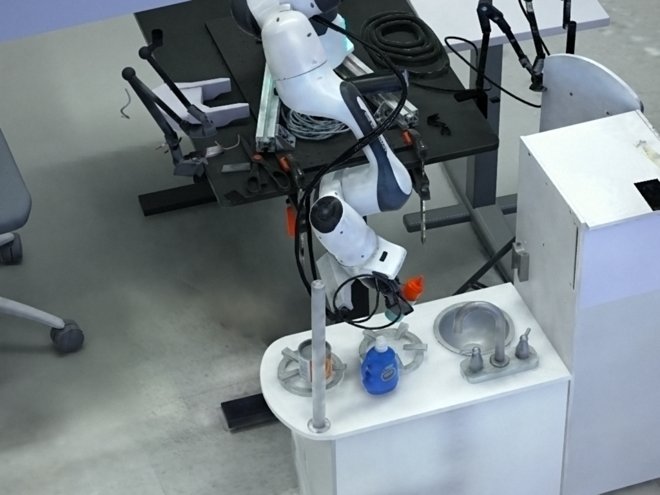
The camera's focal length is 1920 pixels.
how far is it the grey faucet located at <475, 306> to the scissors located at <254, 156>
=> 0.57 meters.
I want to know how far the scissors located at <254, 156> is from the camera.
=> 3.91 meters.
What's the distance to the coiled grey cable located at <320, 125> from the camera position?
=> 3.96 meters.
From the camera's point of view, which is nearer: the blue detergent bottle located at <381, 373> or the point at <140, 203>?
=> The blue detergent bottle located at <381, 373>.
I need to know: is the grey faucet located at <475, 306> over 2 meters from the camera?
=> Yes.
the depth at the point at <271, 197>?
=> 3.84 meters.
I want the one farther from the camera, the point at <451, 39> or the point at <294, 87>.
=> The point at <451, 39>.
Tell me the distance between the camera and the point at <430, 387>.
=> 3.75 meters.
